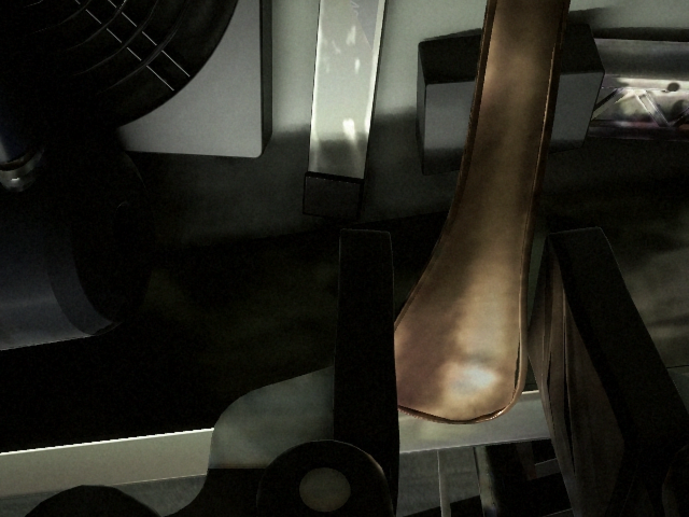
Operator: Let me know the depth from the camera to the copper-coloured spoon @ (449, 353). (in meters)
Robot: 0.119 meters
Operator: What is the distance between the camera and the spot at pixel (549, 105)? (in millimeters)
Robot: 89 millimeters
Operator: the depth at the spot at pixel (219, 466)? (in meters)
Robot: 0.080 meters
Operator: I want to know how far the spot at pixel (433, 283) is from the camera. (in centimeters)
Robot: 11.0 centimeters
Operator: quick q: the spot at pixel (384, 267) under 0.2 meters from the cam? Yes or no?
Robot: yes
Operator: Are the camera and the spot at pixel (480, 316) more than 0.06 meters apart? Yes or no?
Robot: yes
